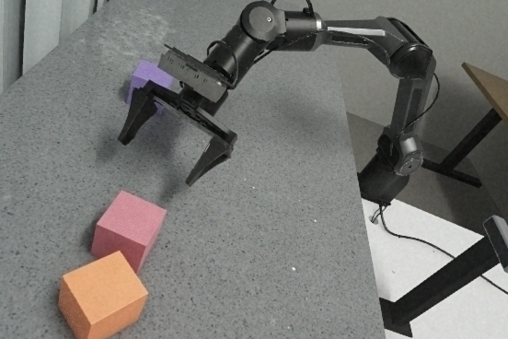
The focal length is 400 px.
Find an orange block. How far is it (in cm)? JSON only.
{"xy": [106, 303], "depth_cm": 38.1}
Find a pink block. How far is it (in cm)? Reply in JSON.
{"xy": [133, 222], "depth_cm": 45.7}
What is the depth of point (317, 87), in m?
1.045
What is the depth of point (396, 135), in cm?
80.0
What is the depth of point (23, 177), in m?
0.519
